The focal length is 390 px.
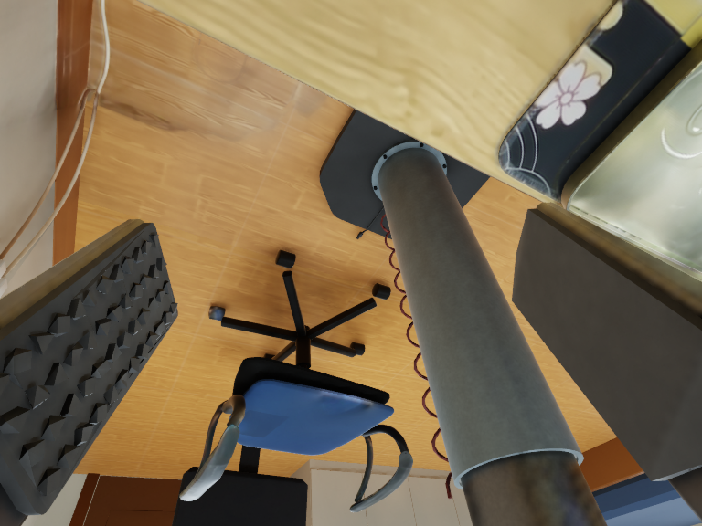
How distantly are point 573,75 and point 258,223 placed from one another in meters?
1.063

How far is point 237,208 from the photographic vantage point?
1.154m

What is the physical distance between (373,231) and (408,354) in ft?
2.755

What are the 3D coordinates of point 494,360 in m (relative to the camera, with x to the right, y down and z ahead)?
(0.210, 0.142, 0.564)

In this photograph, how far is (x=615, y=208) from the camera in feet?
0.971

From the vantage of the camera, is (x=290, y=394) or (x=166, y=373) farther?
(x=166, y=373)

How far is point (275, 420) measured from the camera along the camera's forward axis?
1.164m

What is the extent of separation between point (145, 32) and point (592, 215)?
92.8 centimetres

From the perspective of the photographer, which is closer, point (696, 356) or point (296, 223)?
point (696, 356)

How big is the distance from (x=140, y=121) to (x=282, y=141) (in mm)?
346

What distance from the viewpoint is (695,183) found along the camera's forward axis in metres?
0.286

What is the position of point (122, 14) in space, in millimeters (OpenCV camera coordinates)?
(-468, -511, 791)

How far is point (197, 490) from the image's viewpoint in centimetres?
100.1

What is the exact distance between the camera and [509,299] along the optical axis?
1.603 metres

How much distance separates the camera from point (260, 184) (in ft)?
3.625

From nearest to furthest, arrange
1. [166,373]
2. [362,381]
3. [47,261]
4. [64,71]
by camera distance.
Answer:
[64,71] → [47,261] → [166,373] → [362,381]

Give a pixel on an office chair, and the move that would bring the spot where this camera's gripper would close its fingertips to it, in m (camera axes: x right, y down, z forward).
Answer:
(301, 400), offset (-0.140, 0.391, 1.006)

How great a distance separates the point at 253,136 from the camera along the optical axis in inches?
39.43

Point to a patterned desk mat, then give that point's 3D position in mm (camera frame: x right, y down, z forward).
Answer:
(571, 102), at (134, -97, 234)
